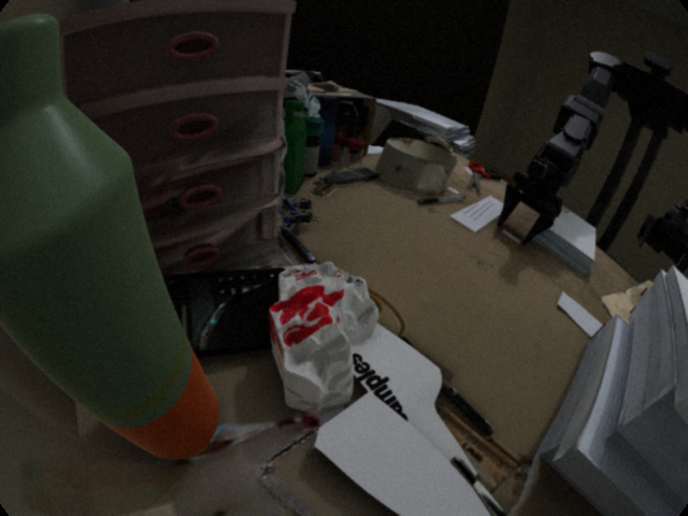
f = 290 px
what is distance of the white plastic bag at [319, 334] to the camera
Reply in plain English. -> From where the picture was taken, the white plastic bag at [319, 334] is about 18.6 cm away.
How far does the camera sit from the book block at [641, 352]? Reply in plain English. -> The distance from the camera to the book block at [641, 352] comes out to 15.1 cm.
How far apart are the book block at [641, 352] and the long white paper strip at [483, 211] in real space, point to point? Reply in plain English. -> A string stretched from the book block at [641, 352] to the long white paper strip at [483, 211] would measure 41.0 cm.
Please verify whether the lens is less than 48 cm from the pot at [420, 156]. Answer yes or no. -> No.
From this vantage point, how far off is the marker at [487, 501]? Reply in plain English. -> The camera is separated from the marker at [487, 501] by 14.4 cm.
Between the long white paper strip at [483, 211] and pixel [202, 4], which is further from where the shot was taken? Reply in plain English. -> Seen from the camera, of pixel [202, 4] and the long white paper strip at [483, 211] the further one is the long white paper strip at [483, 211].
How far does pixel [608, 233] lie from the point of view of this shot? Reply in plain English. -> The distance from the camera to pixel [608, 233] comes out to 76.3 cm.
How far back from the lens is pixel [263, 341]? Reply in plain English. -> Looking through the camera, pixel [263, 341] is about 23.2 cm away.
